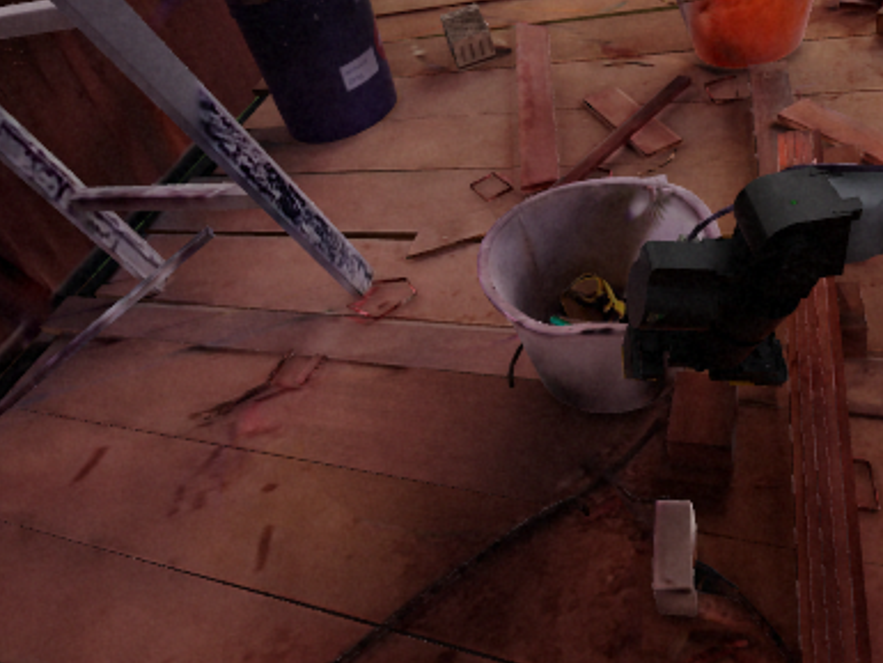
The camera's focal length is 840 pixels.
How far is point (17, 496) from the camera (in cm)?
131.2
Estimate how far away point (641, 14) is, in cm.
189.5
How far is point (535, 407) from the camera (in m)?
1.132
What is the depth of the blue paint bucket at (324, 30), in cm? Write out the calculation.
Actual size ~ 27.4 cm
Edge pixels: (253, 57), (375, 16)
Size in pixels = sqrt((375 - 253)**2 + (57 - 16)**2) = 129 px
Depth = focal length * actual size / size in pixels = 840 * 27.4 / 129 = 178.4 cm
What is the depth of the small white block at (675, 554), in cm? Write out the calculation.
Actual size ~ 11.5 cm
Edge pixels: (675, 500), (675, 614)
Size in pixels = 614 - 500 = 114 px
Depth = focal length * actual size / size in pixels = 840 * 11.5 / 114 = 84.7 cm
